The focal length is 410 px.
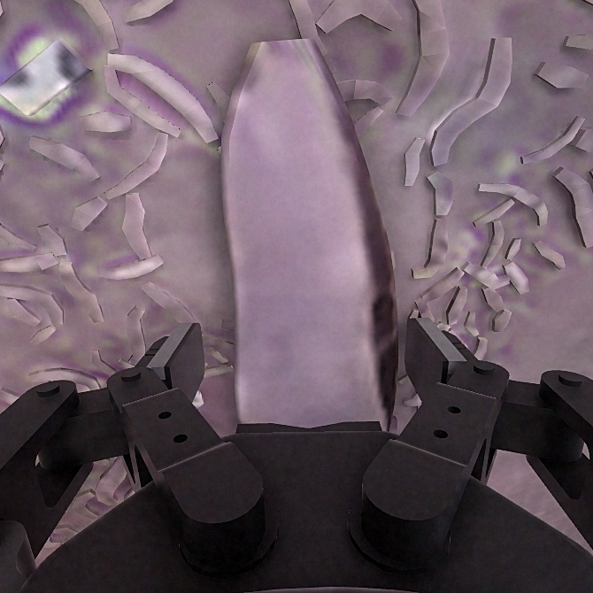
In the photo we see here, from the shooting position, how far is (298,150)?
0.362 feet

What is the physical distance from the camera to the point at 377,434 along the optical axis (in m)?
0.083

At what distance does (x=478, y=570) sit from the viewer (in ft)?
0.179

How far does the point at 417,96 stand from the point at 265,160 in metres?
0.047

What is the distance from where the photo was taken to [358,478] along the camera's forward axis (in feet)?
0.233

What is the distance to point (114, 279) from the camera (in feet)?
0.473

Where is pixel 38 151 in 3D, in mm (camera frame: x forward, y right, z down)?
(118, -75, -42)

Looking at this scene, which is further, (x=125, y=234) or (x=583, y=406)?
(x=125, y=234)

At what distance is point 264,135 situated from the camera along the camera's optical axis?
0.108 m

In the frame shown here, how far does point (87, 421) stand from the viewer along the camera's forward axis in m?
0.099

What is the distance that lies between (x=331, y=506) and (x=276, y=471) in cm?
1.2

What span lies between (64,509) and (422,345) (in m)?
0.107

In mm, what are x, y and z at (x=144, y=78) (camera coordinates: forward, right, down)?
(108, -40, -57)

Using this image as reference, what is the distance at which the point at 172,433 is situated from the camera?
0.075 meters

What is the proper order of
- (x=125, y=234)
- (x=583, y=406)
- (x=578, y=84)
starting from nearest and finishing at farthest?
1. (x=583, y=406)
2. (x=578, y=84)
3. (x=125, y=234)

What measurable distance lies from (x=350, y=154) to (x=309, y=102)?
1.7 cm

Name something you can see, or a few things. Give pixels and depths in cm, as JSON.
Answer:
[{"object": "flat elongated chip", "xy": [319, 267], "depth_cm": 12.7}]

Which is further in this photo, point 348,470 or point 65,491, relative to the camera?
point 65,491
